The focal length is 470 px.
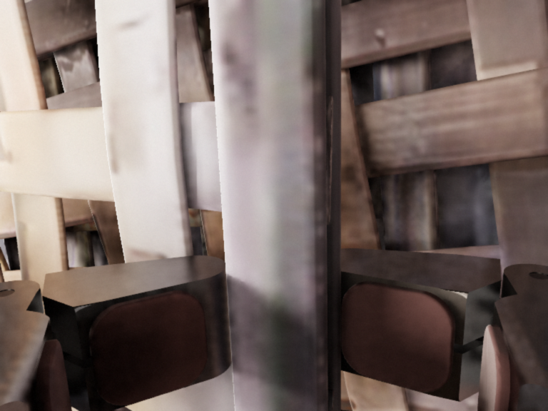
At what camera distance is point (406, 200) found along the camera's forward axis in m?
0.226

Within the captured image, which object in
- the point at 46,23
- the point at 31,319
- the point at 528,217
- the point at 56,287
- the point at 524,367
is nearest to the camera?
the point at 524,367

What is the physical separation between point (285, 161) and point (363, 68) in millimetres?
136

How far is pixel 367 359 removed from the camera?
0.453ft

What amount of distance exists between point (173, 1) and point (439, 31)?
0.115 metres

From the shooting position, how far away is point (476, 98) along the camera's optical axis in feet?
0.641

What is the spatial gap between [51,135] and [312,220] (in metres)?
0.111

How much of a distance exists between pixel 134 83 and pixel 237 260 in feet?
0.210

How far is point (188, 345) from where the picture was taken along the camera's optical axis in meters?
0.135

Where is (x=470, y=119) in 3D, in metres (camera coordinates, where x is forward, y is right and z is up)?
(0.198, 0.082, 0.036)

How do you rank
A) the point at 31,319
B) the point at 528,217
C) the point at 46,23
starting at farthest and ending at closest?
the point at 46,23 > the point at 528,217 > the point at 31,319

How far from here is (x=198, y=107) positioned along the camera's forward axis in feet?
0.465

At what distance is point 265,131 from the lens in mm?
121

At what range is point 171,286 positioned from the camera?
0.132 m

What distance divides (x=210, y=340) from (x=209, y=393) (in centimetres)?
3.2

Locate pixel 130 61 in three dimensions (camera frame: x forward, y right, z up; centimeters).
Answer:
(14.7, -4.5, 4.5)

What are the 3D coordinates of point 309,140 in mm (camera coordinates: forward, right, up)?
(116, 9, 16)

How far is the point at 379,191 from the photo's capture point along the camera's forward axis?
0.783 ft

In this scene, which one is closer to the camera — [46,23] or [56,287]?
[56,287]

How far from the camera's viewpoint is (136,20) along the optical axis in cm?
14.3

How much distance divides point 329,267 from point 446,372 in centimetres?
4.2

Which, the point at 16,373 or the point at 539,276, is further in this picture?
the point at 539,276

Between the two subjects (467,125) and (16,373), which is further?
(467,125)
